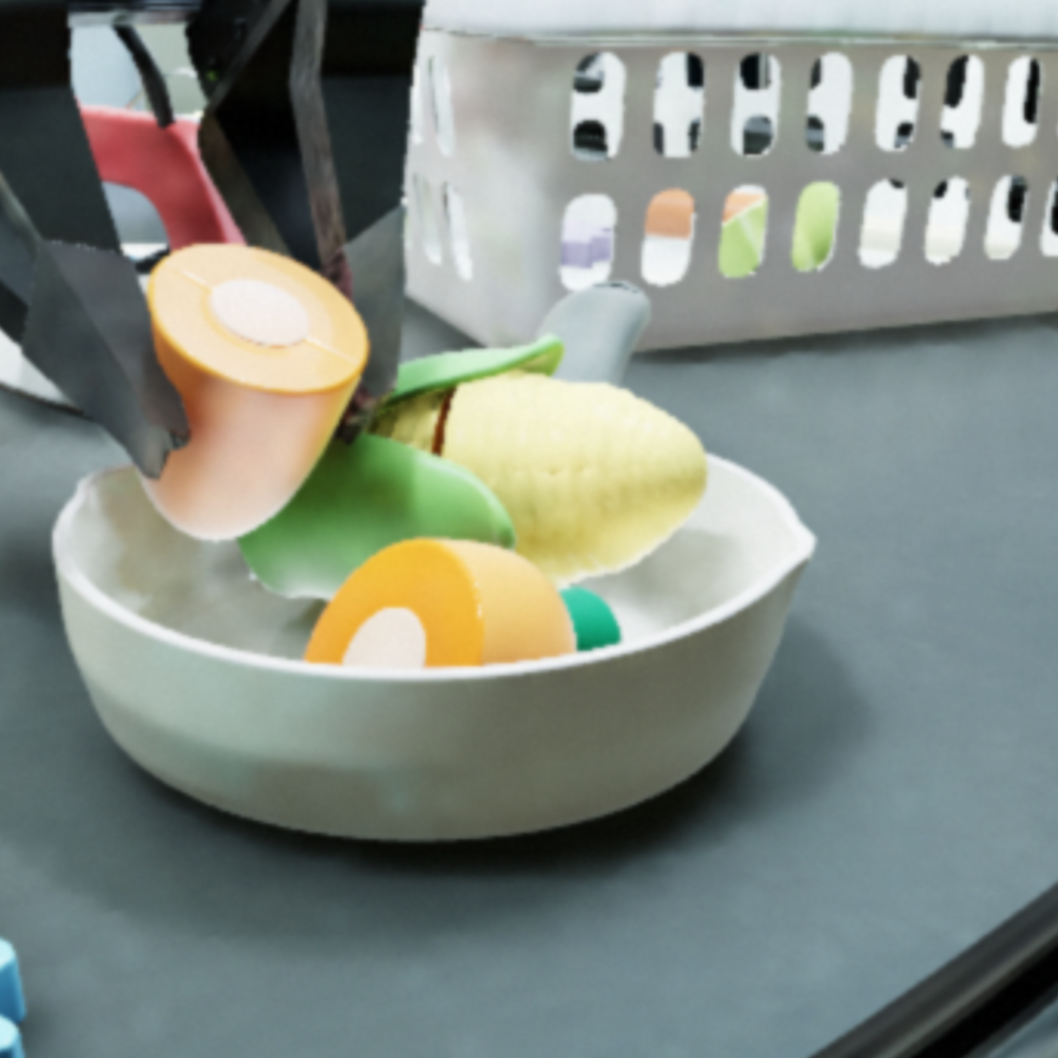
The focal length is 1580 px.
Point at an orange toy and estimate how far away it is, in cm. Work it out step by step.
Position in the image: (260, 353)
Opposite edges: (245, 533), (259, 250)
Size in the image = sqrt((259 - 245)**2 + (533 - 250)**2) = 283 px
Real size ~ 4.5 cm
Depth = focal length * real size / size in the image = 1580 * 4.5 / 283 = 25.1 cm
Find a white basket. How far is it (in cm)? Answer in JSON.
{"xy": [812, 7], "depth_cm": 41.0}
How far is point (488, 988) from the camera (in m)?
0.18
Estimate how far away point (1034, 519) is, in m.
0.33
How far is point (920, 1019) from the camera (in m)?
0.15
